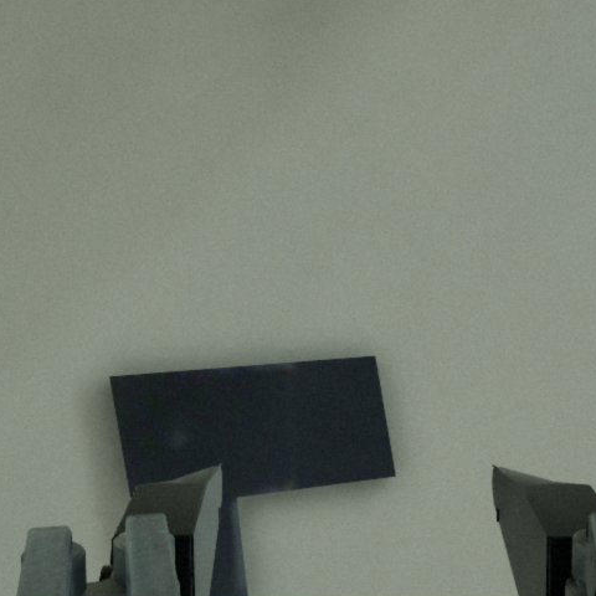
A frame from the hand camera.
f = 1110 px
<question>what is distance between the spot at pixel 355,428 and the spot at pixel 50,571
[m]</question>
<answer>About 0.279 metres.</answer>
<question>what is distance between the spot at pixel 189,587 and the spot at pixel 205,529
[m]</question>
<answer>About 0.020 metres.</answer>
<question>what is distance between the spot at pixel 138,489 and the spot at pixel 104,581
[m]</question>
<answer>About 0.029 metres.</answer>
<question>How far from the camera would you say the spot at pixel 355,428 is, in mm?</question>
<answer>The depth is 411 millimetres.</answer>
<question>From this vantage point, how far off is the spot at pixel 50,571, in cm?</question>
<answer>13.7 centimetres.</answer>
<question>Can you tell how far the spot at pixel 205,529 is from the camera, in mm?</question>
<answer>About 194 millimetres.</answer>
